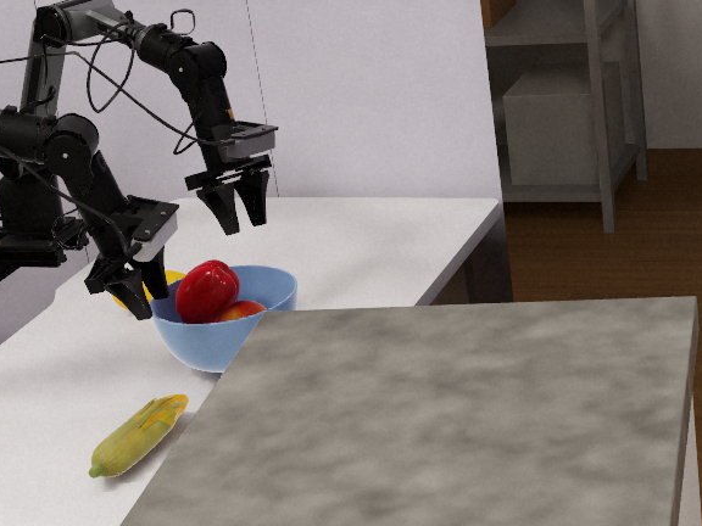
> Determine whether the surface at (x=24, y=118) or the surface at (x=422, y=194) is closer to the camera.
the surface at (x=24, y=118)
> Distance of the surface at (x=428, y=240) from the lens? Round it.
9ft
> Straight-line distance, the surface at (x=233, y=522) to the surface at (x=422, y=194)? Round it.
5ft
